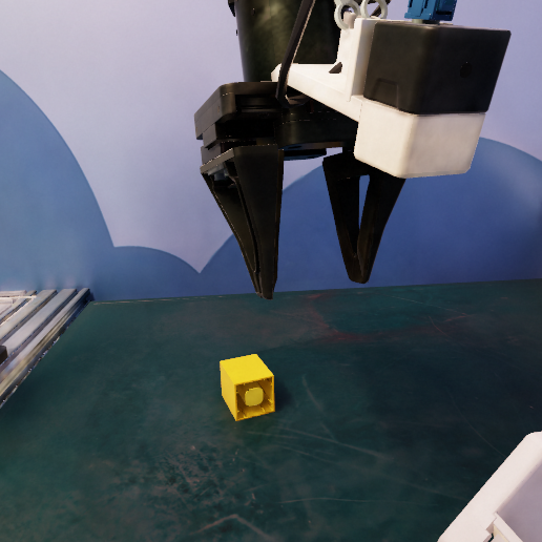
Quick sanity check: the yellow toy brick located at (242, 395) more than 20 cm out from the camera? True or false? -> true
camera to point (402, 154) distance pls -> 14.6 cm
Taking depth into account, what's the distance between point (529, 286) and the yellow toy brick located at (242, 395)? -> 45.9 cm
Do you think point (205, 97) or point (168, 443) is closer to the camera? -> point (168, 443)
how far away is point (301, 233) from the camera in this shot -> 66.1 cm
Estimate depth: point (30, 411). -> 35.8 cm
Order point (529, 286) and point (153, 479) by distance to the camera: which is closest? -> point (153, 479)
